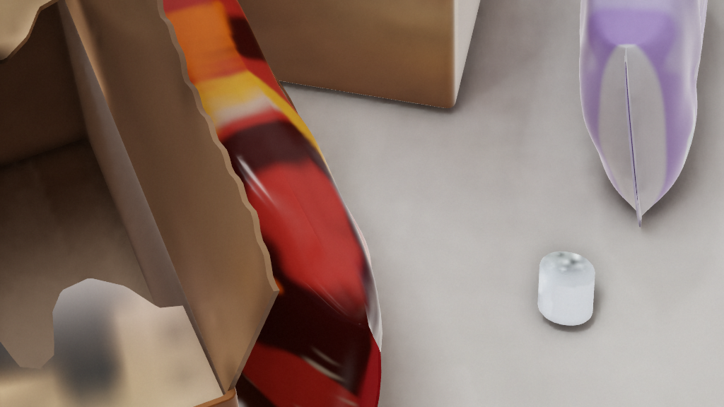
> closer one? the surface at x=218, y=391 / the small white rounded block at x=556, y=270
the surface at x=218, y=391
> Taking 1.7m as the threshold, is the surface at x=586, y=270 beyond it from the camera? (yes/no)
no
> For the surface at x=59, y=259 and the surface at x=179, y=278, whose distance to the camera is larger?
the surface at x=59, y=259
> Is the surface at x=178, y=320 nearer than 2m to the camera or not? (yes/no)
yes
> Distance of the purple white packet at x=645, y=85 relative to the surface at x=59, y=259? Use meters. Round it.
around 0.24m
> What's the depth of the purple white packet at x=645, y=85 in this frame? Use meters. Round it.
around 0.89m
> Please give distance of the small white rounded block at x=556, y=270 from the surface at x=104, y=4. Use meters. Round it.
around 0.21m
